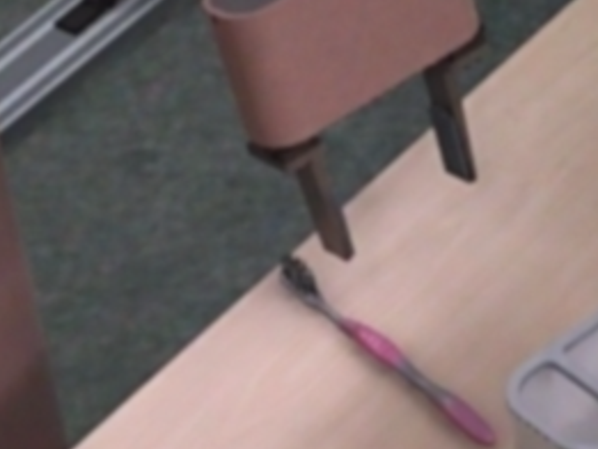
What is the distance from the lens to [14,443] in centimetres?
216.6

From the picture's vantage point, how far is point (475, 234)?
2.005 m

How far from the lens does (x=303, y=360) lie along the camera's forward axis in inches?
76.62

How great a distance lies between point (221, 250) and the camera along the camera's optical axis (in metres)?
2.914

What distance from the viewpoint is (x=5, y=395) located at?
2.142 metres

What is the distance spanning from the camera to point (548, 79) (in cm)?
209.9

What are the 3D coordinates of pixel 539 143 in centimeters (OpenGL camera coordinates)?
(13.6, 4.6, -205.7)

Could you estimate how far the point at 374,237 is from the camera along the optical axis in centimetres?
201.4

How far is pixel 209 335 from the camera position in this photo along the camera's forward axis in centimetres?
197.0

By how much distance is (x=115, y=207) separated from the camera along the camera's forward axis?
9.744 ft

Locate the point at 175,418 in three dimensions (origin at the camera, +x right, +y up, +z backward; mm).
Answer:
(-66, -103, -1925)
